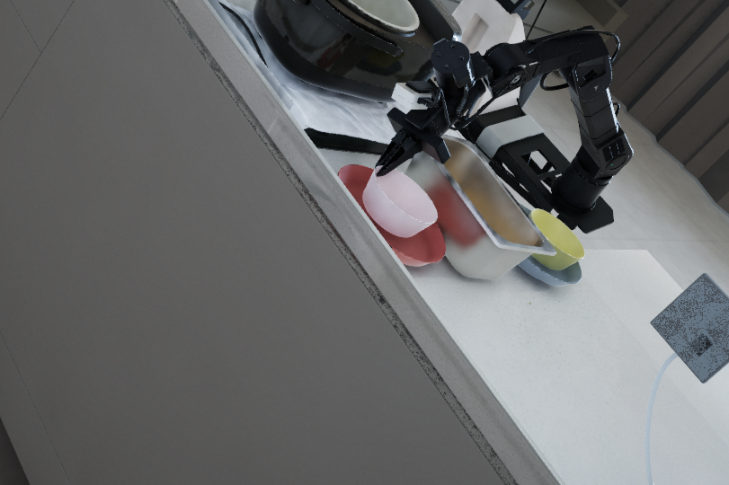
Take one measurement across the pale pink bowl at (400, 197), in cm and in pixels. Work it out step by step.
True size ≈ 10.7 cm
Edges: (370, 176), (423, 229)
Size in the image = √((423 − 370)² + (229 − 176)²) = 75 px
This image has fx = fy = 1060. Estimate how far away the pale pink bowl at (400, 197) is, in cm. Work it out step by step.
Depth = focal length × true size / size in the image = 1060 × 10.7 / 75 = 151.2 cm
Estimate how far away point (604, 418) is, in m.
1.550
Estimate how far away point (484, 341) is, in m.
1.512
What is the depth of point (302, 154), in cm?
155.6
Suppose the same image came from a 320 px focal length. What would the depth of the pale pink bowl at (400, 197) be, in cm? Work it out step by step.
Depth = focal length × true size / size in the image = 320 × 10.7 / 75 = 45.7 cm
